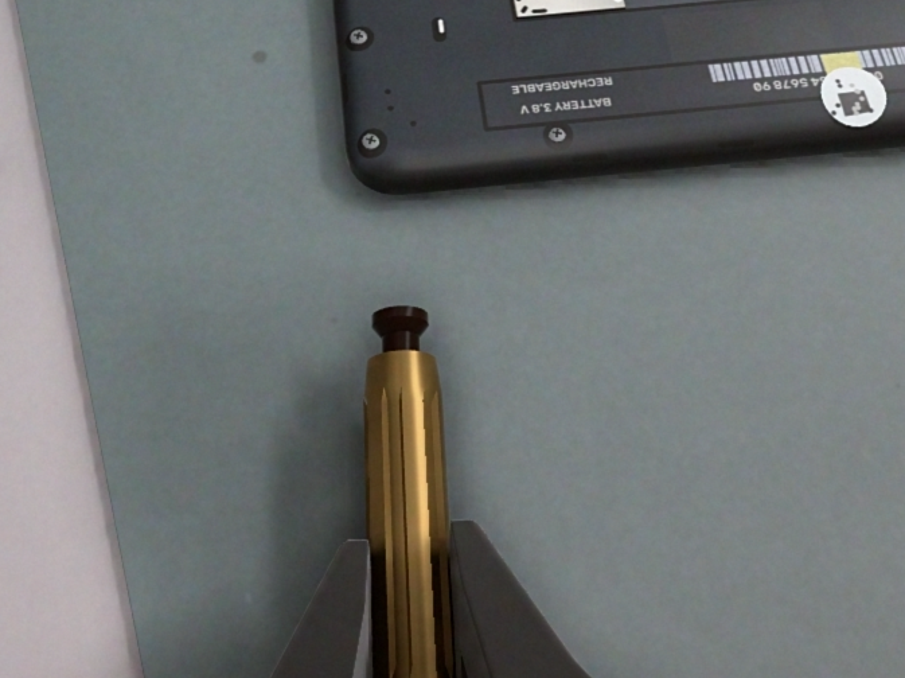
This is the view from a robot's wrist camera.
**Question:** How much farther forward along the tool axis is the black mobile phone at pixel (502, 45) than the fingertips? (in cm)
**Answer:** 6.6 cm.

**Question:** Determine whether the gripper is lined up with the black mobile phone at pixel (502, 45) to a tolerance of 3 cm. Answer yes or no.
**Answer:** No.

